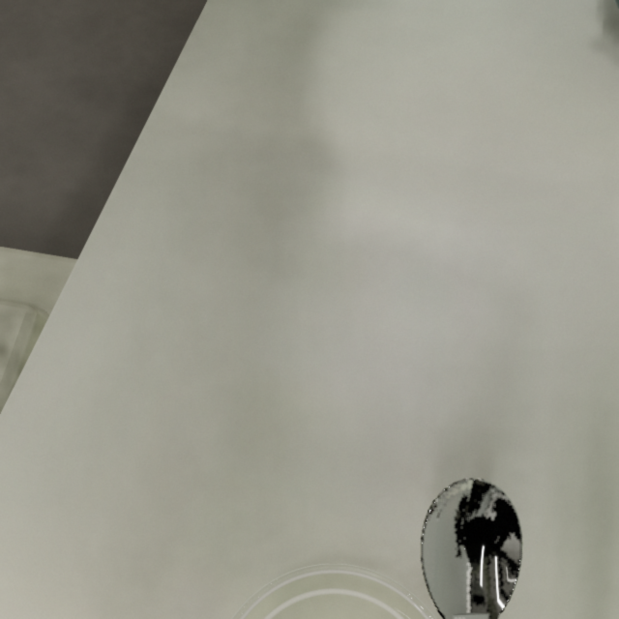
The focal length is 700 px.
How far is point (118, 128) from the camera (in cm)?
133.8
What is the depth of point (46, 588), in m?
0.261
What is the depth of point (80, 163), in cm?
128.3
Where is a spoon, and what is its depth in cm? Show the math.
Pixel: (456, 551)
Opposite edges: (419, 548), (523, 548)
Size in the image = 523 - 419 = 104 px
Physical size ~ 2.7 cm
Distance from the camera = focal length * physical size / size in the image = 700 * 2.7 / 104 = 18.2 cm
